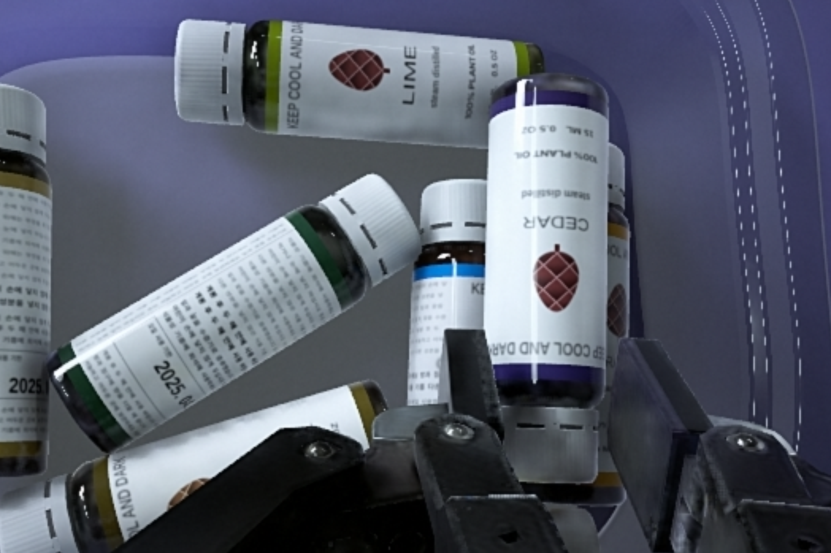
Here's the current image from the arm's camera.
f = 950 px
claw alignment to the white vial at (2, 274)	Left 10 cm / up 2 cm
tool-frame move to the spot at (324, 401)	Left 4 cm / down 1 cm / forward 1 cm
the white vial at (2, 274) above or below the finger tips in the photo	Above
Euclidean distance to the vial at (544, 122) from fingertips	5 cm
